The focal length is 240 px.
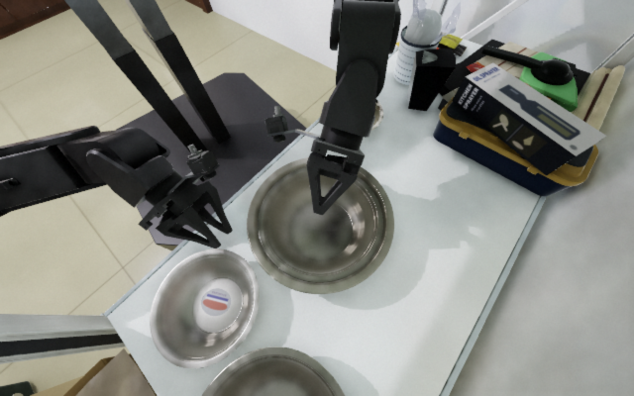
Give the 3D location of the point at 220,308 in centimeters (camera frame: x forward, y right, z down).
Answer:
(40.8, -16.8, 19.2)

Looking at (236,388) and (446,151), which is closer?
(236,388)

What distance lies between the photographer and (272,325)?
0.393m

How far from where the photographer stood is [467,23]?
819 millimetres

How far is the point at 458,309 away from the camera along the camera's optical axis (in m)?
0.391

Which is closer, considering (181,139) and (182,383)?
(182,383)

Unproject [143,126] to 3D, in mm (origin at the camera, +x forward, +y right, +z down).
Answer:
(903, -667, -276)

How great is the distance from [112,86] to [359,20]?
177.4 centimetres

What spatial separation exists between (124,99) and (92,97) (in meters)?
0.204

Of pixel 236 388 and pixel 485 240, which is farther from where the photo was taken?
pixel 485 240

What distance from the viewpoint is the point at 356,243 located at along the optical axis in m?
0.433

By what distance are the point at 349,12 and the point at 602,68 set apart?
729 mm

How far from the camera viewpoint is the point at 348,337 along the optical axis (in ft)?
1.248

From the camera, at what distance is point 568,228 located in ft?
1.241

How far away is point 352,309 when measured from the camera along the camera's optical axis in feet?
1.307

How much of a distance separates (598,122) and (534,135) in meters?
0.214

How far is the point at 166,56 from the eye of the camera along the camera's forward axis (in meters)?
0.566

